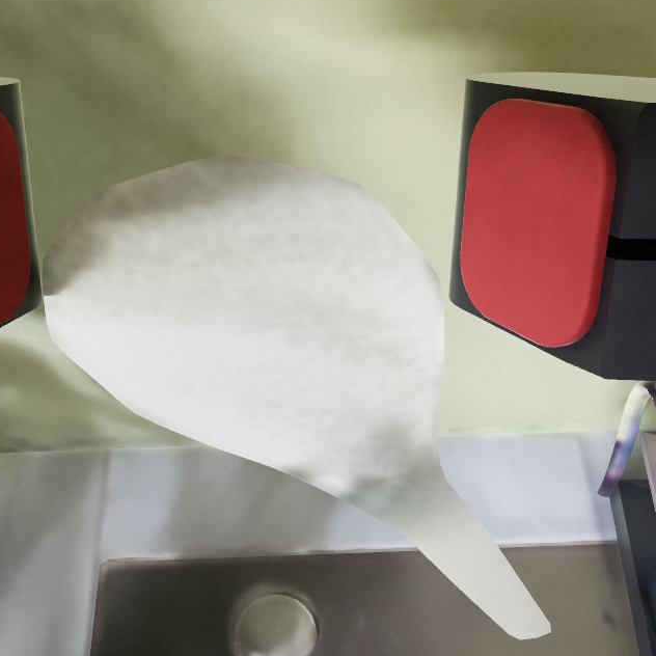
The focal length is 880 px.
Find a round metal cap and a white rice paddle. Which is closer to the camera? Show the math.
Round metal cap: at (267, 647), depth ≈ 41.7 cm
White rice paddle: at (315, 304), depth ≈ 16.1 cm
Compare the depths: 16.1 < 41.7
Closer: white rice paddle
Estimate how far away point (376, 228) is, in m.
0.15
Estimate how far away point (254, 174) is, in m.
0.14
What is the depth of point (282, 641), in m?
0.42
